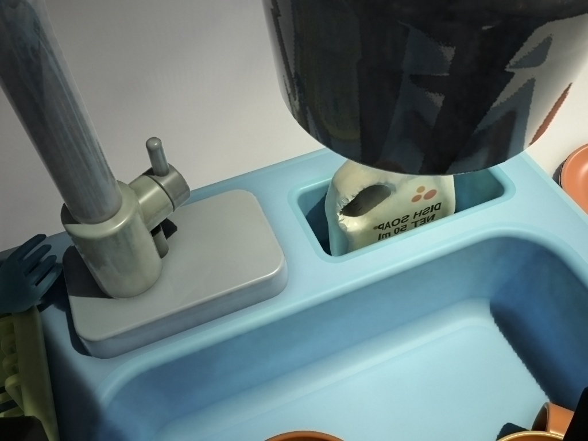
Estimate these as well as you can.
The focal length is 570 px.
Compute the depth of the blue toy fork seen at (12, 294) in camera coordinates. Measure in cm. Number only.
22.1
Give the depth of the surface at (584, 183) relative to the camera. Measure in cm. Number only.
38.5
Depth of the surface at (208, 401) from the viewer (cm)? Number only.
25.2
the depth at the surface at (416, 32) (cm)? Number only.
3.8
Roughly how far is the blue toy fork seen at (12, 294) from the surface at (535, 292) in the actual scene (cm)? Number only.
22.4
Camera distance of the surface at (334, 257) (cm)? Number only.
24.2
